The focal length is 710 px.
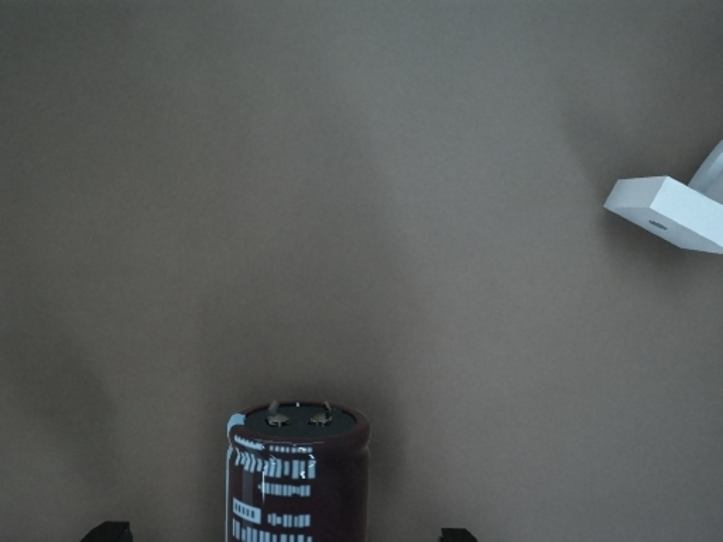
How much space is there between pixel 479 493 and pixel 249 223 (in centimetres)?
8.9

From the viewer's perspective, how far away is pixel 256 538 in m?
0.150

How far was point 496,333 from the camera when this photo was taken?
17.7 cm

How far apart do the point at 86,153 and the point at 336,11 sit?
0.069 metres

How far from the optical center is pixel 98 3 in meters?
0.170

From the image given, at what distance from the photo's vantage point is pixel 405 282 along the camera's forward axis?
176 millimetres

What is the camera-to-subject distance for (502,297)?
0.177m

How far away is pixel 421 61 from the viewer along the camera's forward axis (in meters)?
0.171

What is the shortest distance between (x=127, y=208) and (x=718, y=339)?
149 mm

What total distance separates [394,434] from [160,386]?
0.197 feet

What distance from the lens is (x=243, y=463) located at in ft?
0.499

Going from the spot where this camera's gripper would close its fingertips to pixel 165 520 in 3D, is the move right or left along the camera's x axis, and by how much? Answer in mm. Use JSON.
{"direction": "left", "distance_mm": 33}

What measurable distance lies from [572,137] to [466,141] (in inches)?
1.01

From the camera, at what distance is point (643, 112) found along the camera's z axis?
172 millimetres

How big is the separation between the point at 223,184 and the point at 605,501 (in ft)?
0.409

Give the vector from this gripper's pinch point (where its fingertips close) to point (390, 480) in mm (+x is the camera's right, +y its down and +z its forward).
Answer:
(24, -11, 22)

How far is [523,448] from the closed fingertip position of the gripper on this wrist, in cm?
6.4

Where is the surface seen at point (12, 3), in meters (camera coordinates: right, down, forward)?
(-0.083, -0.064, 0.170)

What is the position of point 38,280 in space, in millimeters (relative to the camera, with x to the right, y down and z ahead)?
(-80, 2, 176)

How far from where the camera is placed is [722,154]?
16.7 cm

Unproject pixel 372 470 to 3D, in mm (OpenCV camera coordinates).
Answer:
(3, 51, 181)
